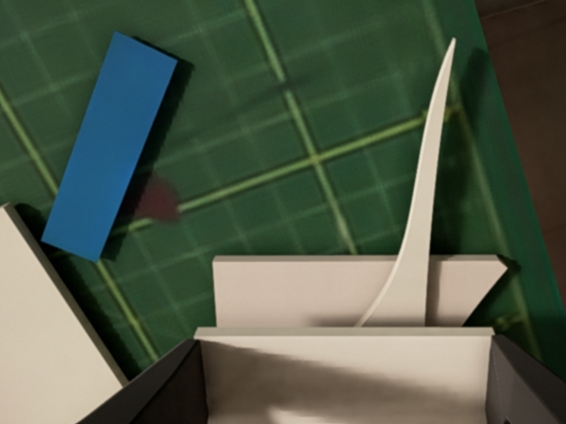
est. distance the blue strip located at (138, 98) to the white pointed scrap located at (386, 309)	62 millimetres.
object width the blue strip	12 millimetres.
